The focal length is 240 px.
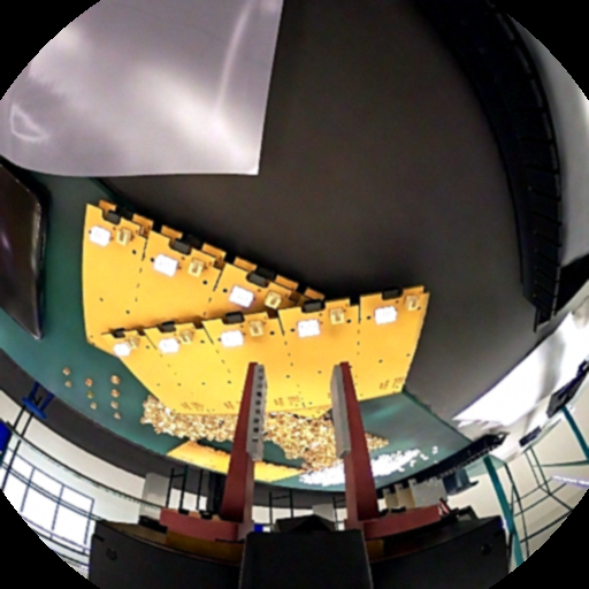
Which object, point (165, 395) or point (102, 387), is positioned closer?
point (165, 395)

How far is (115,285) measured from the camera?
0.111 meters

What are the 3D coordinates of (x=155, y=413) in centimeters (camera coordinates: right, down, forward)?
(-13.7, 11.8, 19.3)

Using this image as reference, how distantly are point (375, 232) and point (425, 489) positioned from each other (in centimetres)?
74.8

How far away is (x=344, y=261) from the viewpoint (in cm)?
13.1

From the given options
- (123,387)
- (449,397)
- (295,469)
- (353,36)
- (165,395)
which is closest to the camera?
(353,36)

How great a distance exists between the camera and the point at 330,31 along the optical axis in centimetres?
6.3

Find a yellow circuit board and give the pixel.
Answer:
(221,461)

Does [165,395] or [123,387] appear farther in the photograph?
[123,387]

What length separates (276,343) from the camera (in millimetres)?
132

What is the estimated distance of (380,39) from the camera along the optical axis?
6.3 cm

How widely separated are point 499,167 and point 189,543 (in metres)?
0.228

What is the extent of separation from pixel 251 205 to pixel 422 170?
0.090 meters

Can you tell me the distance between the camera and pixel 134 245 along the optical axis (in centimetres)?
10.0

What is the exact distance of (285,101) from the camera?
8.4cm

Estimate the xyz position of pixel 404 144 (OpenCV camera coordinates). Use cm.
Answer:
(5.4, -7.4, 9.5)

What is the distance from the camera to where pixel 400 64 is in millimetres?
71

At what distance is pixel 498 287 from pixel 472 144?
11.6 centimetres
